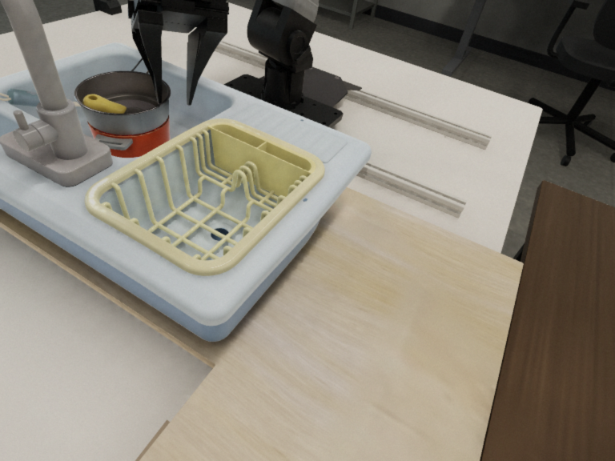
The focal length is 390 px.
1. What's the distance from my viewpoint to the yellow dish rack at 275,165?
Somewhere near 405 mm.
2. Along the viewing direction, how far away is the surface at 475,343?
Maybe 385 mm.
3. What's the camera depth reading for the surface at 158,263?
Maybe 294 mm.
